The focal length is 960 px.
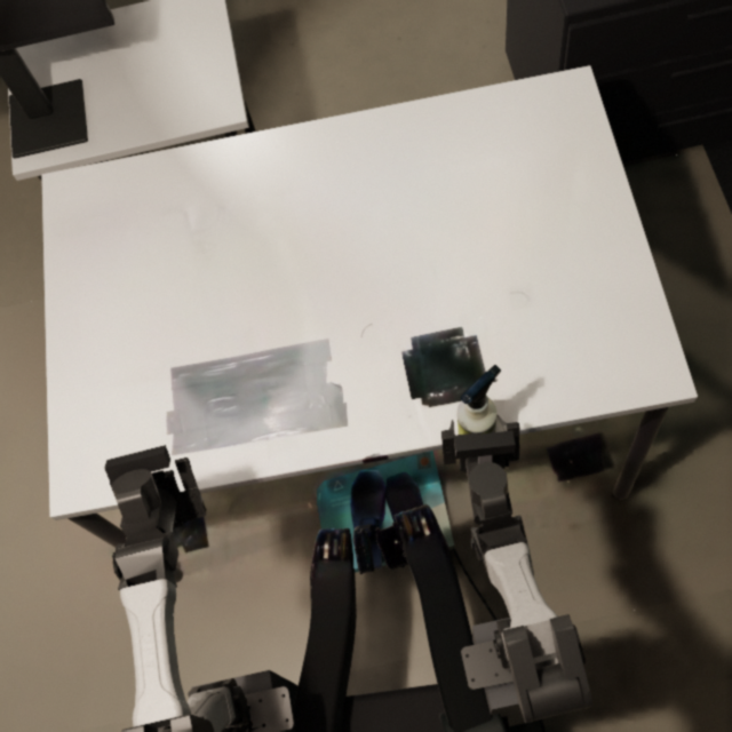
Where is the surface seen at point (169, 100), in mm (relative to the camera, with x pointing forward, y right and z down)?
(2197, -447, -606)

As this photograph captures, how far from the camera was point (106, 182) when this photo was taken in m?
2.125

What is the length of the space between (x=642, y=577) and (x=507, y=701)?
90.9cm

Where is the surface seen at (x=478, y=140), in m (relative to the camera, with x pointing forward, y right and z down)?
(2.065, 0.241, -0.484)

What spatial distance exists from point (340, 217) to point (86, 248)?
0.548 meters

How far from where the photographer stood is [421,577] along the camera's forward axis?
1891 millimetres

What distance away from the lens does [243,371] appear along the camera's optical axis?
190.8 cm

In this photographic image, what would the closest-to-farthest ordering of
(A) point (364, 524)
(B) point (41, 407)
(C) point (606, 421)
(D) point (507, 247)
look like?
(D) point (507, 247)
(A) point (364, 524)
(C) point (606, 421)
(B) point (41, 407)

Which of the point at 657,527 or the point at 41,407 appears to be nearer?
the point at 657,527

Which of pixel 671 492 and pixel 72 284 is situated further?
pixel 671 492

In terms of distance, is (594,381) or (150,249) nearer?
(594,381)

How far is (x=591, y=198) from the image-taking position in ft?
6.491

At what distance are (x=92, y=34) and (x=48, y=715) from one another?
1.679 meters

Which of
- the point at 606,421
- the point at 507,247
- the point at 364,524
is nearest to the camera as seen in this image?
the point at 507,247

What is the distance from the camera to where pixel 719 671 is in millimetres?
2299

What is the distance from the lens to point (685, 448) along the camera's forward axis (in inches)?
99.23

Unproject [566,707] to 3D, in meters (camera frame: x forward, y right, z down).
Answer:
(1.245, 0.259, 0.441)

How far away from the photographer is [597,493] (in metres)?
2.499

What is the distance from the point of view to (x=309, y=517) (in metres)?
2.555

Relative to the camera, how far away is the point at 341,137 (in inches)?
82.87

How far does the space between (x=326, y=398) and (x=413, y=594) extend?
2.632ft

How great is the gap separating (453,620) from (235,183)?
1019mm

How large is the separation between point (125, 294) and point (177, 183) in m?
0.282
